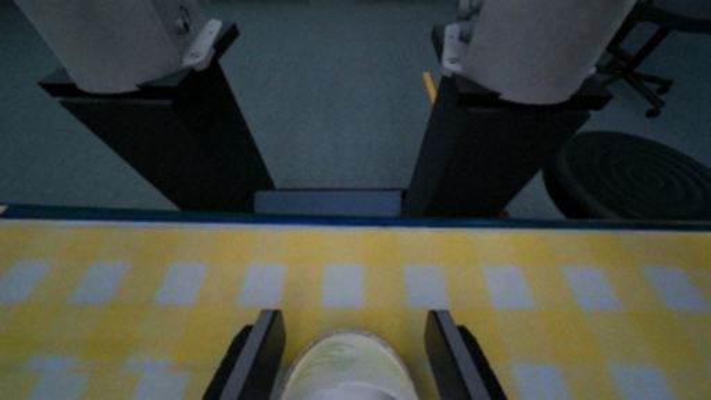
Estimate, in the real 3D scene, the distance from the point at (59,297) to the point at (703,393). Answer in centimeters. No need to be exact. Say it as you would aloud.
Answer:
Thirty-seven centimetres
Estimate, in the real 3D scene, the distance from the point at (97,28) to the point at (557,363). Answer in centimeters. No need to be exact. Say it as you would aloud.
Answer:
Forty-seven centimetres
Estimate, in the real 3D scene, the distance from the point at (17,221) to the point at (197,122). Answer in centimeters. No need to be exact. Say it as you would aloud.
Answer:
Twenty centimetres
Is the point at (197,122) at less than 60 centimetres from the camera?
Answer:
Yes
depth of the point at (17,221)
Answer in centimeters. No need to be exact. Say it as you would aloud.
Answer:
Eighteen centimetres
Is the point at (557,363) more distant from the camera than 30 centimetres?
Answer:
No
Tell me: the point at (460,347) or the point at (59,297), which is nearer the camera?
Answer:
The point at (460,347)
How much extra distance from the camera does the point at (97,28) have compared with the point at (703,393)? Answer in centimeters. No need to be exact. Say it as you would aloud.
Answer:
Twelve centimetres
